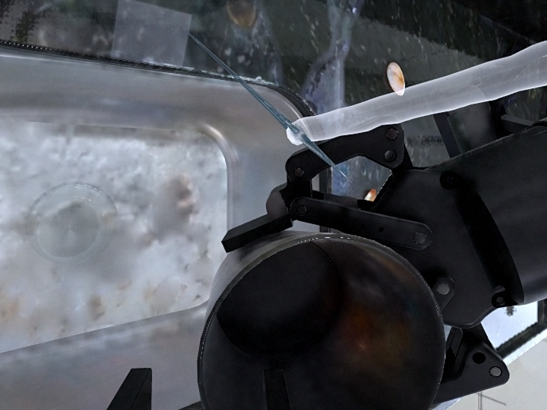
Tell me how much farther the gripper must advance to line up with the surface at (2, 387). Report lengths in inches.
Approx. 10.0 in.
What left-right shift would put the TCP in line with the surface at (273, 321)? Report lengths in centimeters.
Roughly 2.8 cm to the right.
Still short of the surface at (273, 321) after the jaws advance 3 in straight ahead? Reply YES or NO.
YES
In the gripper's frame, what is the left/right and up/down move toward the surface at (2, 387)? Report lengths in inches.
Go 8.2 in to the left and 4.7 in down.
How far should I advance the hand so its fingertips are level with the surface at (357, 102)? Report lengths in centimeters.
It's 35.8 cm.
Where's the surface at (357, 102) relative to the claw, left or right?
Pretty sure it's right.
